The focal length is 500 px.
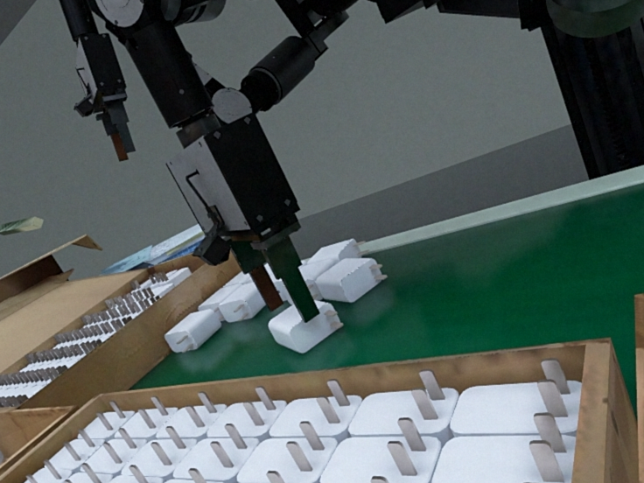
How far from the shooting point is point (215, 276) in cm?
70.7

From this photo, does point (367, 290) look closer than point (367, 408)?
No

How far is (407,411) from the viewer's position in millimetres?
223

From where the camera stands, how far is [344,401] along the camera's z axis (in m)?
0.247

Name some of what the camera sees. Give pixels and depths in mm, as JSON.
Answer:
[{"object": "cardboard carton", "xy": [37, 269], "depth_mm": 1092}]

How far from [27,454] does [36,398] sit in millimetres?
162

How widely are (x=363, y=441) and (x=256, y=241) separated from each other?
21.4cm

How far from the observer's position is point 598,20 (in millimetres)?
381

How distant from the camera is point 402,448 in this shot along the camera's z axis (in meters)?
0.181

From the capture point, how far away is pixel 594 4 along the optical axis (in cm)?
36.3

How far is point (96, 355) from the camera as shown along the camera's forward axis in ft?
1.801

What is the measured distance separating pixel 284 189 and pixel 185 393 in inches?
6.62

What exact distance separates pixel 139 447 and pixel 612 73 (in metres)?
0.983

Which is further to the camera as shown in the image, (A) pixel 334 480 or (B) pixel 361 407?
(B) pixel 361 407

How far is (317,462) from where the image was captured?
21.7 centimetres

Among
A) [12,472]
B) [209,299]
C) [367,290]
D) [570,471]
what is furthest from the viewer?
[209,299]

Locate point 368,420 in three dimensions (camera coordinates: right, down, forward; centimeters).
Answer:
(2.2, 8.4, 22.9)

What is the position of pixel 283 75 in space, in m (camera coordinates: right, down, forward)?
(-0.077, -0.326, 1.006)
